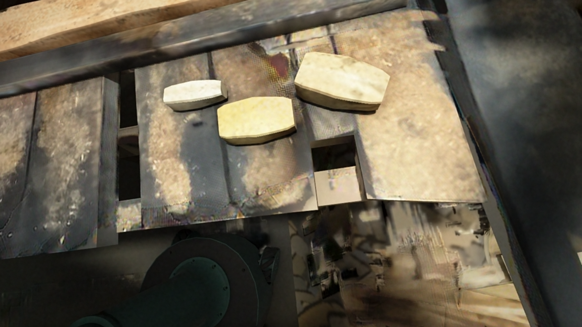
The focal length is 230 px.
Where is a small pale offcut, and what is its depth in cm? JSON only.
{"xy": [206, 89], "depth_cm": 23.7}
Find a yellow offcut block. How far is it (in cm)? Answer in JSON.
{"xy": [265, 126], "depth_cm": 21.3}
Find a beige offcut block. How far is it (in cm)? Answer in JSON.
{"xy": [365, 87], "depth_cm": 20.4}
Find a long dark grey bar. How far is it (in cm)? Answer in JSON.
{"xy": [51, 69], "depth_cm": 27.5}
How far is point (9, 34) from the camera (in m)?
0.297
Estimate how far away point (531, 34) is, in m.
0.222
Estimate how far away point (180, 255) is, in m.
0.889
